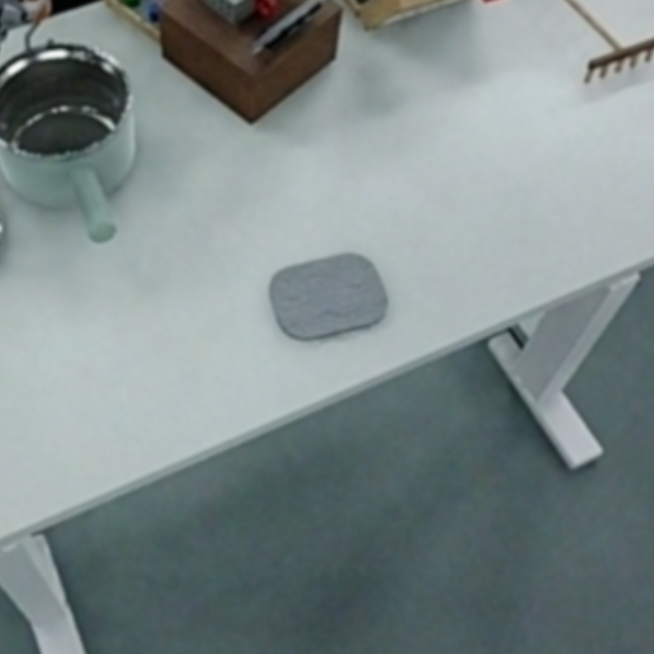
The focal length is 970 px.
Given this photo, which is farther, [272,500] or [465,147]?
[272,500]

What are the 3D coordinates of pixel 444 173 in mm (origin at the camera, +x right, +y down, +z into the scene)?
(129, -172, 1088)

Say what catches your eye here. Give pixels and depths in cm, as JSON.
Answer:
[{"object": "grey rounded plate", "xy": [348, 307], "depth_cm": 98.8}, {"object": "green pot", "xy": [65, 130], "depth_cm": 106.3}, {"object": "wooden box", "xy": [391, 2], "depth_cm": 108.9}]

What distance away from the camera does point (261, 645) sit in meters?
1.659

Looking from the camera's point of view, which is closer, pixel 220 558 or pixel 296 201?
pixel 296 201

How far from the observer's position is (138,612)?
1.662 m

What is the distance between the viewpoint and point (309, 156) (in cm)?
108.3

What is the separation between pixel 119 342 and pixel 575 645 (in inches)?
43.22

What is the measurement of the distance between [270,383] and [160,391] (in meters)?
0.107

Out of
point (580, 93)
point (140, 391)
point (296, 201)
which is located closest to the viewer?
point (140, 391)

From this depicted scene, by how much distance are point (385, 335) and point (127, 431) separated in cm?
27.3

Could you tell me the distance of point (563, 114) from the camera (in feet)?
3.748

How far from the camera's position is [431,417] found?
6.171ft

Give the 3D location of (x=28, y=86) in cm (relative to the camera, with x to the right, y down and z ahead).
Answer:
(-33.2, -26.8, 102.9)

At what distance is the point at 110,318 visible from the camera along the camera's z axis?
38.03 inches

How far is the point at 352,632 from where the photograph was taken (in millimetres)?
1685

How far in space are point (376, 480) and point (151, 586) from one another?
1.455 feet

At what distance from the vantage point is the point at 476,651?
5.555ft
